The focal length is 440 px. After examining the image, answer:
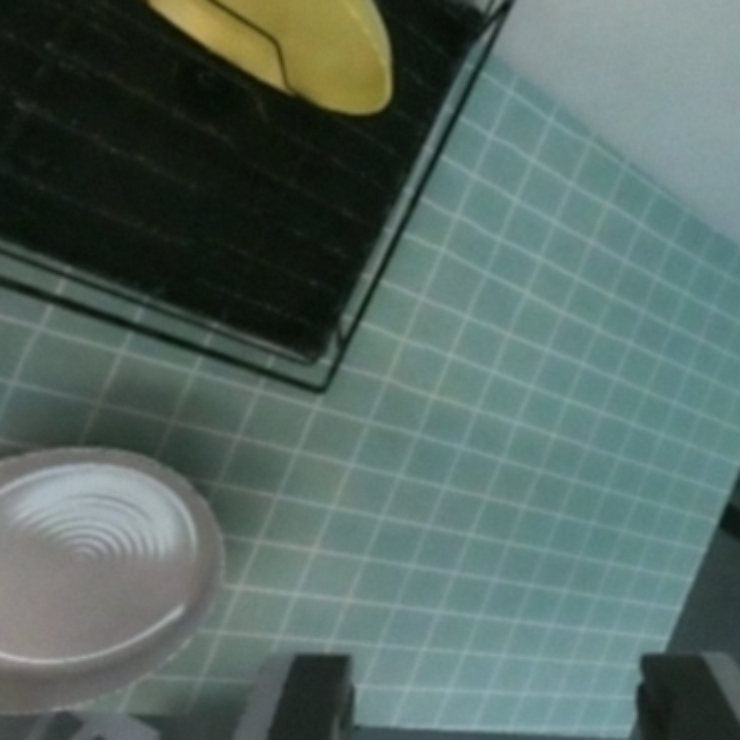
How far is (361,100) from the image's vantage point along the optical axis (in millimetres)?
270

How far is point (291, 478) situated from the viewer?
41.5 centimetres

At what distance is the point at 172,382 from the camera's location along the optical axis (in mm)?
375

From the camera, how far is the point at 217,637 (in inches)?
17.43

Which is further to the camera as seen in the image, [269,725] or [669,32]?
[669,32]

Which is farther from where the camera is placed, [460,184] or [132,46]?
[460,184]

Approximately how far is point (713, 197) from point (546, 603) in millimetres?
480

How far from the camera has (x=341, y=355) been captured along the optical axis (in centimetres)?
25.6

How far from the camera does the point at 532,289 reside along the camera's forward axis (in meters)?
0.41

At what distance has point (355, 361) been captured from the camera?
1.296 ft

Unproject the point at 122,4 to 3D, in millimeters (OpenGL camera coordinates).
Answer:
(-155, 242, -286)

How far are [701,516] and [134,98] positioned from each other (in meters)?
0.73

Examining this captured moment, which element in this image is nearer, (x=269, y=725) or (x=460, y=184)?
(x=269, y=725)

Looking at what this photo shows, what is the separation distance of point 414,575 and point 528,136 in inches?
17.18

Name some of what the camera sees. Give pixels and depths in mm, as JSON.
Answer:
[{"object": "light grey plate", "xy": [8, 569], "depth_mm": 374}, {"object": "black dish rack", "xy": [249, 215], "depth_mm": 336}]

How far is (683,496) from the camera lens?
0.52 meters

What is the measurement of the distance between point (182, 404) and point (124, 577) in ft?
0.41

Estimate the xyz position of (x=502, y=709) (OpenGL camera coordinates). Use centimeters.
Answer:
(16.1, -36.2, -53.9)
